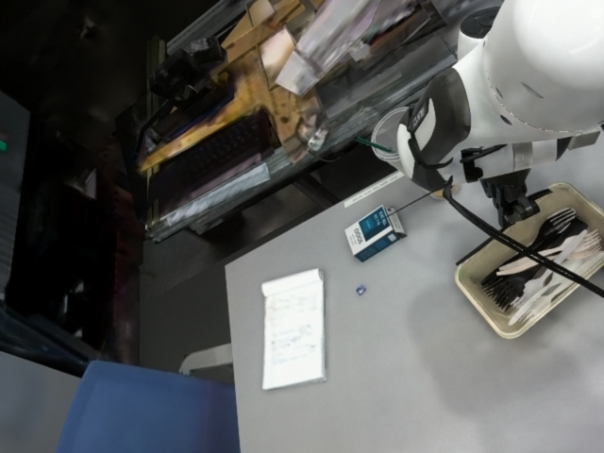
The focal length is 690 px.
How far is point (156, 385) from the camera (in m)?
1.407
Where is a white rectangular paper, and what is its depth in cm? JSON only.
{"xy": [295, 333], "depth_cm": 125.4}
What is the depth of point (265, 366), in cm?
126.0
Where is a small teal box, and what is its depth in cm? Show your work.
Location: (361, 232)
Opposite edges: (350, 246), (398, 218)
Apparent size = √((398 − 350)² + (246 − 218)²) = 56 px
Real size ≈ 10.0 cm
Distance from the camera = focal length × real size / apparent size = 690 × 10.0 / 56 = 123.2 cm
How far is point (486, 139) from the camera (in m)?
0.564
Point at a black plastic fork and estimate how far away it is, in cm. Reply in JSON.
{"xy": [547, 233], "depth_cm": 102.8}
